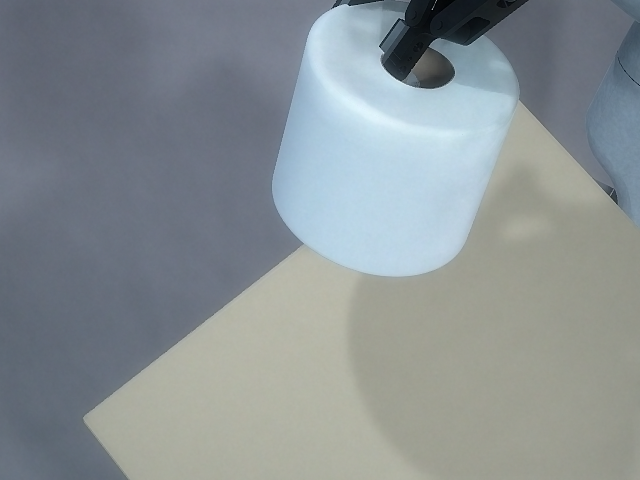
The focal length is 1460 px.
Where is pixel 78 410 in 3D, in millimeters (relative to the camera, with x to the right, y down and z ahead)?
(-283, 200, 1709)

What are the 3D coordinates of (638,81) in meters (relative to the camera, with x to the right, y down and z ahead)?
(0.271, -0.135, 1.242)

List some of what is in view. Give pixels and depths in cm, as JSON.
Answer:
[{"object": "toilet paper roll", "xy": [368, 207], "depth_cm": 76.3}]

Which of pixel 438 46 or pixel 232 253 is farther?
pixel 232 253

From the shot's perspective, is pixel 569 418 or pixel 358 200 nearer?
pixel 358 200

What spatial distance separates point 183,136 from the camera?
1.81 m

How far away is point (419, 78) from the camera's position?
800 mm

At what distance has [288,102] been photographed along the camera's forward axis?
1.83m

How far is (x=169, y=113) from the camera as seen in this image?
1823 millimetres

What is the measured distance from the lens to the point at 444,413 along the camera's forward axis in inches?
35.28

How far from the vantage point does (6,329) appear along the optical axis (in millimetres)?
1740

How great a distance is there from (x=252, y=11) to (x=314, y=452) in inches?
41.94

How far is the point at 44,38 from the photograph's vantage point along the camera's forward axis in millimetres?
1855

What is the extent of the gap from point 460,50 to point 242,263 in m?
1.00

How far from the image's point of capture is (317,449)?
89.0 cm

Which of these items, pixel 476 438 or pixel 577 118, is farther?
pixel 577 118

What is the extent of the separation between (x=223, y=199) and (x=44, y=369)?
297 millimetres

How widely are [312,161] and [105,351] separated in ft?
3.31
